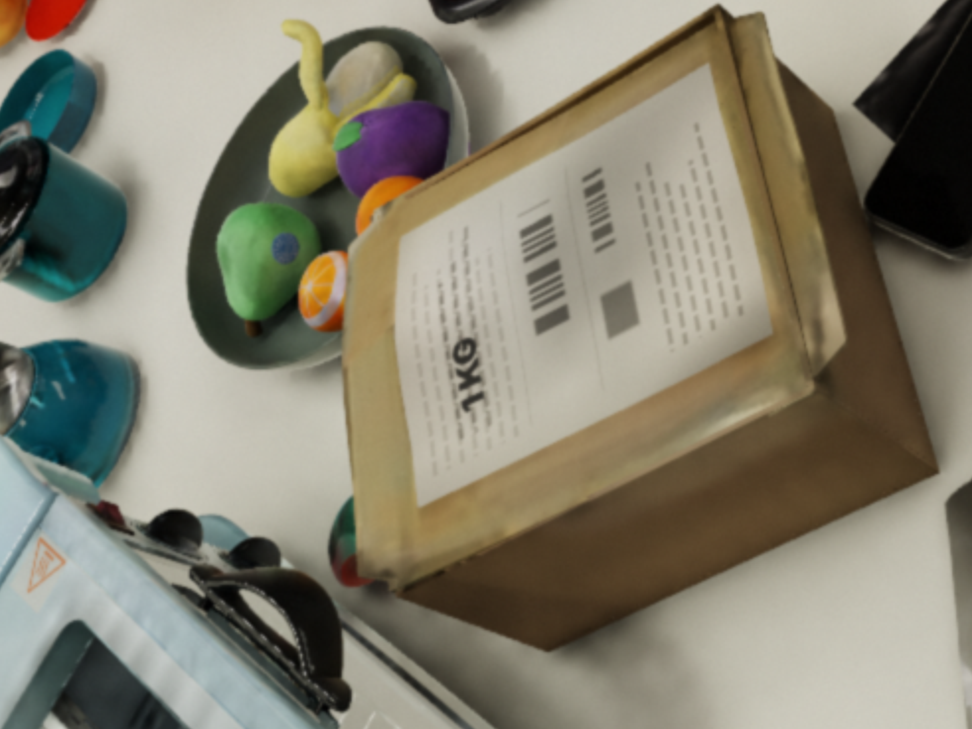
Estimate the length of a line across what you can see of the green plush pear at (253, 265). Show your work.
Actual size: about 7.2 cm
Opposite edges: (227, 295), (300, 212)
Size in pixels = sqrt((300 - 227)^2 + (295 - 212)^2) = 111 px
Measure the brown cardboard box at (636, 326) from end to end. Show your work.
Actual size: about 28.7 cm
Opposite edges: (349, 458), (866, 221)
Size in pixels = sqrt((866 - 349)^2 + (458 - 221)^2) = 569 px
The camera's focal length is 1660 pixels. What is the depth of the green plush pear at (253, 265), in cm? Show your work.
Distance = focal length * actual size / size in pixels = 1660 * 7.2 / 111 = 107.7 cm
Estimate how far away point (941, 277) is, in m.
0.83
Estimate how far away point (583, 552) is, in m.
0.79
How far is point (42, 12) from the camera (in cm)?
152.9
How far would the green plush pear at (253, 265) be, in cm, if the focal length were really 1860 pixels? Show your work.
Distance = focal length * actual size / size in pixels = 1860 * 7.2 / 111 = 120.6 cm
